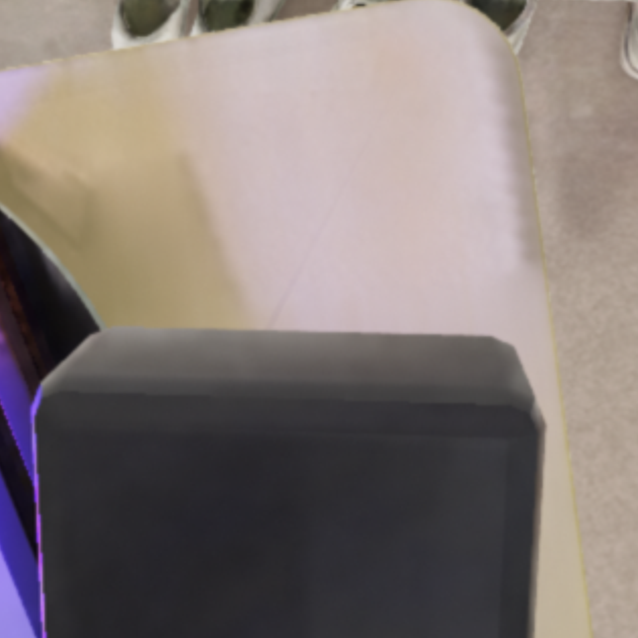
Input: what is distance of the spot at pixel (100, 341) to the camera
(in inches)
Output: ~6.1 in
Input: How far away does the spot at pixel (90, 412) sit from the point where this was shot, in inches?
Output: ~5.4 in
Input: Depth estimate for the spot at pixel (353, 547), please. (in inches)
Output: ~5.4 in
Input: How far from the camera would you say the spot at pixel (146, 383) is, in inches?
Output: ~5.4 in
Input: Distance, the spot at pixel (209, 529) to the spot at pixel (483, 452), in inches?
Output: ~1.4 in
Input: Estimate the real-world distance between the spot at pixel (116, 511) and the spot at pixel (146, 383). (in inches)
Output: ~0.7 in
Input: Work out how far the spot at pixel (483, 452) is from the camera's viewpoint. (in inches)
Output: ~5.3 in
